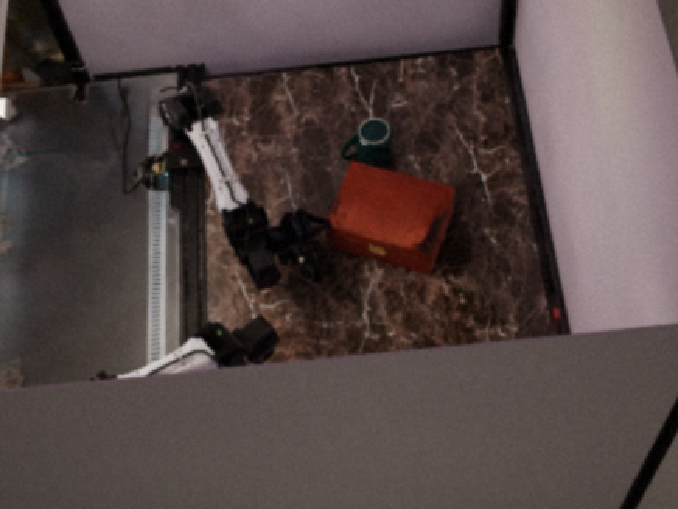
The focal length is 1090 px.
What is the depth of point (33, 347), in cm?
228.9
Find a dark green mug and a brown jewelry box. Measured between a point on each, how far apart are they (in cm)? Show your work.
Dark green mug: pixel (373, 131), depth ≈ 237.4 cm
Brown jewelry box: pixel (364, 200), depth ≈ 228.0 cm
Difference in the image plane ≈ 15.9 cm
Depth difference = 237.4 - 228.0 = 9.4 cm
Distance = √(difference in the image plane² + depth difference²) = √(15.9² + 9.4²) = 18.5 cm
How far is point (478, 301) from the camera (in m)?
2.240
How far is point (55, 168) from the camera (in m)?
2.509
